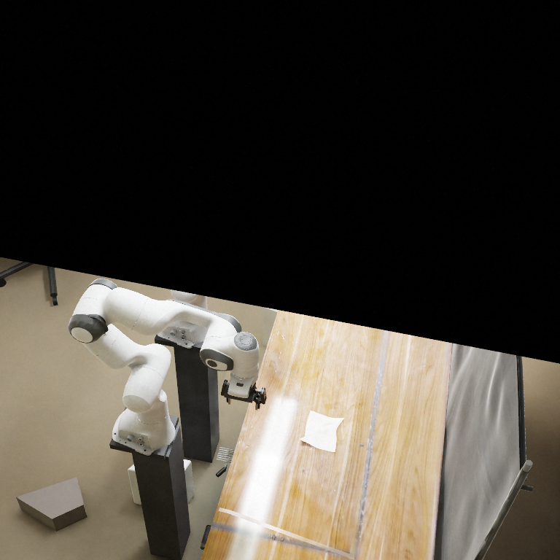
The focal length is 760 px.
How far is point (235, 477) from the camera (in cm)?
267.6
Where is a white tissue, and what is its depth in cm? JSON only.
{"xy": [326, 426], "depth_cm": 283.5}
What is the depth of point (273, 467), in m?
2.712
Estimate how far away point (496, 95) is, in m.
1.521
